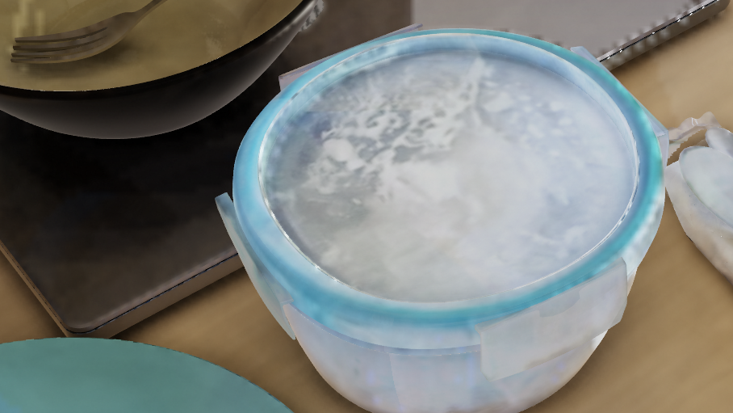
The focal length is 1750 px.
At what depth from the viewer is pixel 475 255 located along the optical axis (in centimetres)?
64.1

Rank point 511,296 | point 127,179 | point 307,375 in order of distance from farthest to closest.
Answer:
1. point 127,179
2. point 307,375
3. point 511,296

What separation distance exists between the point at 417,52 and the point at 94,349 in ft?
0.580

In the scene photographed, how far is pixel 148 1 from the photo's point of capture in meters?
0.850

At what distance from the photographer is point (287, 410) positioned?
0.661 meters

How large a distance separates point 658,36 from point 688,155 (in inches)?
3.35

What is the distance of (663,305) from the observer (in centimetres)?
70.9

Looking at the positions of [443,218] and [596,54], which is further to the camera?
[596,54]

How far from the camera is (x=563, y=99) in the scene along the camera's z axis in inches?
27.27

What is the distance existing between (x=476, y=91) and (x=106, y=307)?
17.4cm

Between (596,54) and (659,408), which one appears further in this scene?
(596,54)

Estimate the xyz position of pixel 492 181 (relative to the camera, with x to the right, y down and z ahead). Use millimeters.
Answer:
(48, -10, 668)

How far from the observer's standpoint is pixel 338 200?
66.5 centimetres

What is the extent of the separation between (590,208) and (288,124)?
0.125m

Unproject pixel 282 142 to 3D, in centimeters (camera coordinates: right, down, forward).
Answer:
(-3.3, -2.5, 68.6)

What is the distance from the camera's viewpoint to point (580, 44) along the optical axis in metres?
0.807

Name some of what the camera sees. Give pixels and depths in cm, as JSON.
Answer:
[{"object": "fork", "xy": [119, 25], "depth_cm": 81.1}]

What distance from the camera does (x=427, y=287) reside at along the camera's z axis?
631mm
